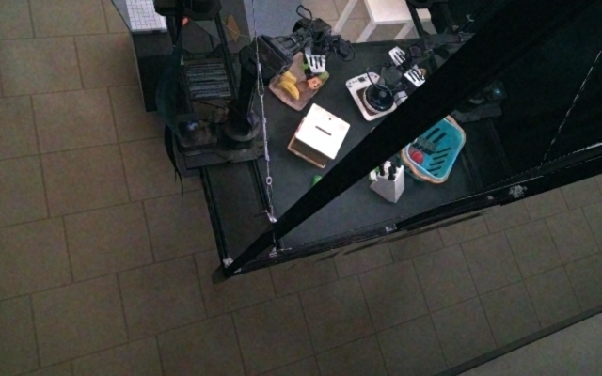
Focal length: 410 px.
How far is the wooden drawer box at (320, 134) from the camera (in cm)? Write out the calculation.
Physical size ≈ 17.9 cm
Opposite edges: (306, 159), (332, 114)
Apparent size = √((332 − 306)² + (159 − 114)²) = 52 px
Distance = focal length × physical size ÷ apparent size = 410 × 17.9 ÷ 52 = 141.1 cm
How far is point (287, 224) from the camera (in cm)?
56.3
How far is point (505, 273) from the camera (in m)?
2.443
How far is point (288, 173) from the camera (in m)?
1.403
